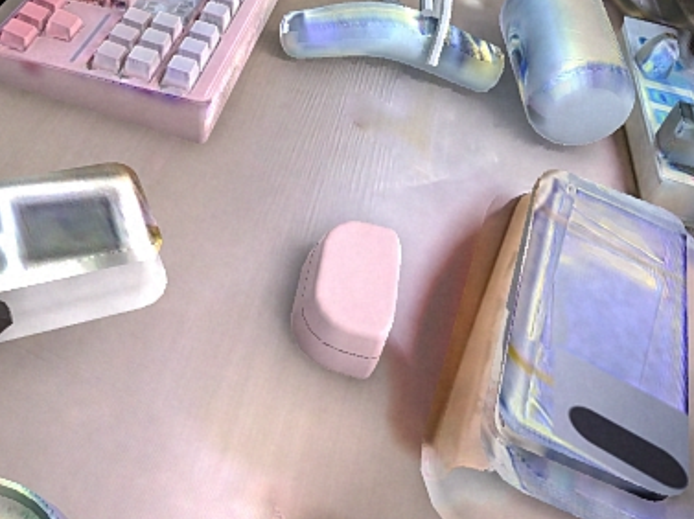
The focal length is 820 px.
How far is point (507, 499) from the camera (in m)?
0.340
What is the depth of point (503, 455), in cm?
34.0
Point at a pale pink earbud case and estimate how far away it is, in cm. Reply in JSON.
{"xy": [337, 286], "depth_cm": 38.9}
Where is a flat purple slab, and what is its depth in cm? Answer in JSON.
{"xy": [632, 383], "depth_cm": 36.5}
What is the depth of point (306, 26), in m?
0.534
